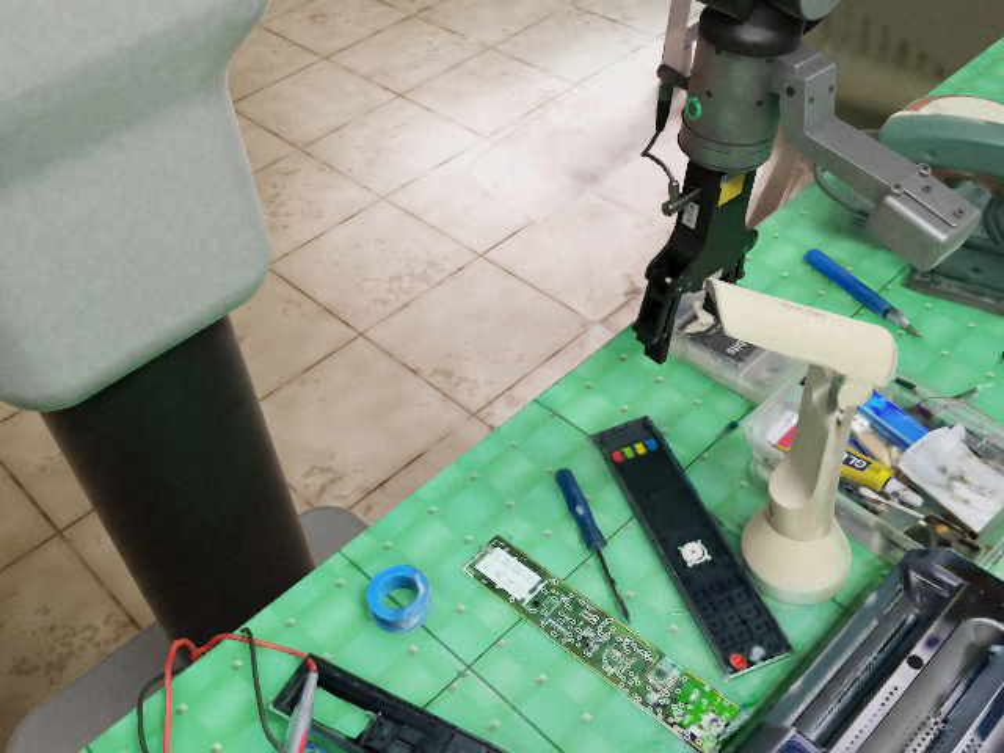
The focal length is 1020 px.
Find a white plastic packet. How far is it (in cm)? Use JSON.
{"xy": [976, 477], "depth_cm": 65.8}
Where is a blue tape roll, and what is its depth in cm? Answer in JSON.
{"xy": [380, 585], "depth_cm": 64.7}
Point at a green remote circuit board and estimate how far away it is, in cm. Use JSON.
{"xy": [618, 662], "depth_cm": 61.1}
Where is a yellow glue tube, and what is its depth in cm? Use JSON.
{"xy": [849, 469], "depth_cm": 67.7}
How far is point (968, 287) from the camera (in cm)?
81.2
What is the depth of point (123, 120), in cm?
47.8
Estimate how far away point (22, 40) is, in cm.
41.4
